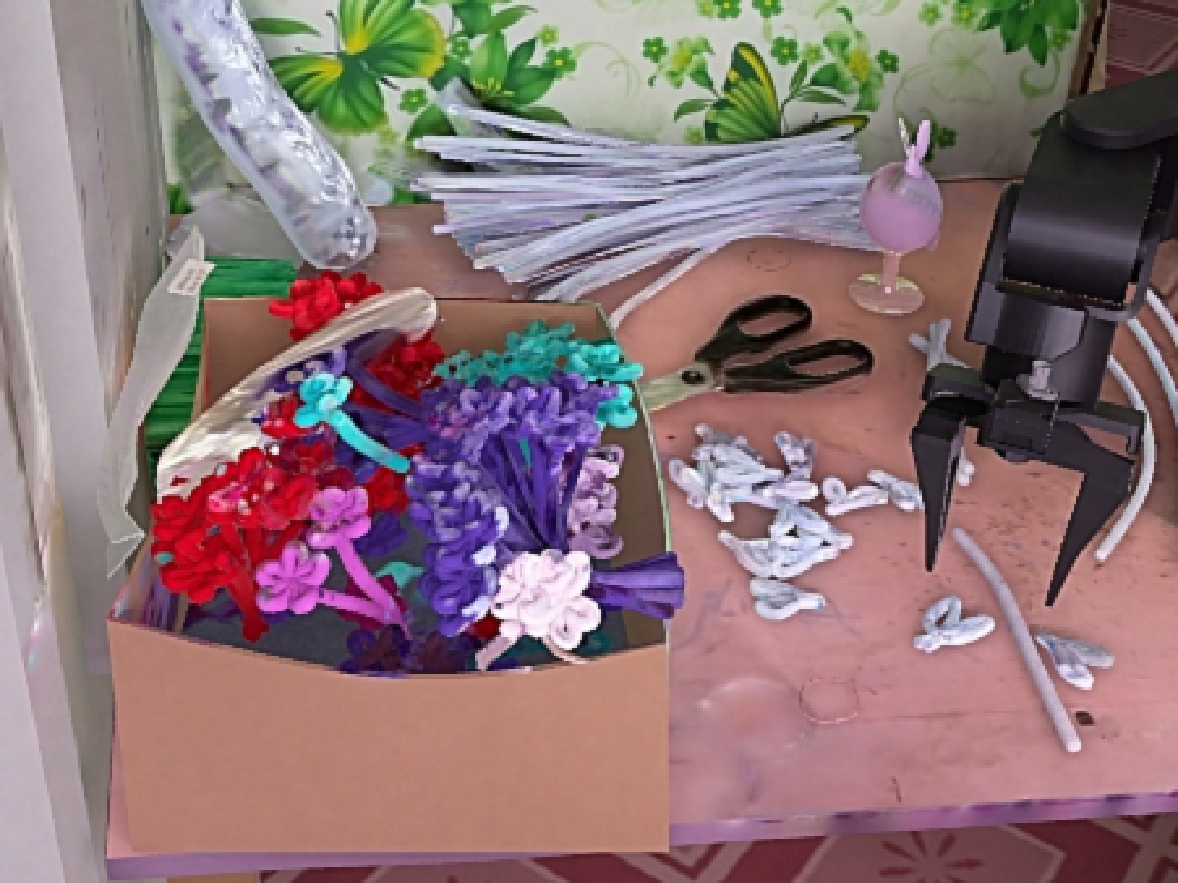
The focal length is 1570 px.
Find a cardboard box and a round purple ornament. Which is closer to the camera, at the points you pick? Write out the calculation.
Cardboard box: at (241, 730), depth: about 63.8 cm
Round purple ornament: at (907, 207), depth: about 102.2 cm
Compare the depths: 63.8 < 102.2
Answer: cardboard box
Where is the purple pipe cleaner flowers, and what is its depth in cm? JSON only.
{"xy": [445, 495], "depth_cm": 60.6}
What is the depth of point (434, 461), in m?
0.631
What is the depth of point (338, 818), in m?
0.674
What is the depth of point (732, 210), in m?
1.113
